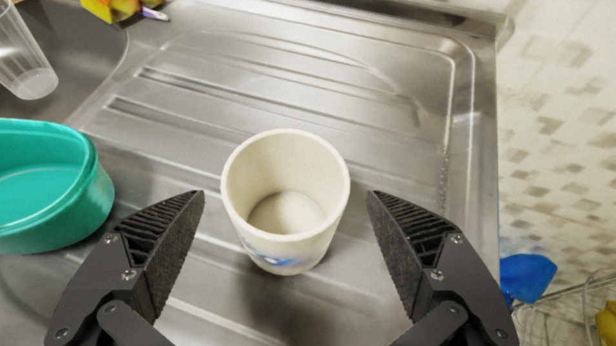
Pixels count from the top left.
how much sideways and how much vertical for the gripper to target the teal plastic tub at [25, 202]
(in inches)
Go 8.8 in left and 2.1 in down.

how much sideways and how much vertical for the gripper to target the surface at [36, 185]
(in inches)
Go 8.8 in left and 1.8 in down.

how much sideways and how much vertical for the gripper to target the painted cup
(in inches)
Go 0.0 in left and 1.8 in down.

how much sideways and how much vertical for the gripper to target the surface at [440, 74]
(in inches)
Go 7.1 in right and 1.0 in up.

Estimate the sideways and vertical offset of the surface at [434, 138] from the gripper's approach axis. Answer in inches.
Move 5.8 in right and 0.8 in down.

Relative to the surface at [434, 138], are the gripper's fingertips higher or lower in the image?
In the image, the gripper's fingertips appear lower than the surface at [434, 138].

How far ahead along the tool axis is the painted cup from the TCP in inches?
2.3 in ahead.

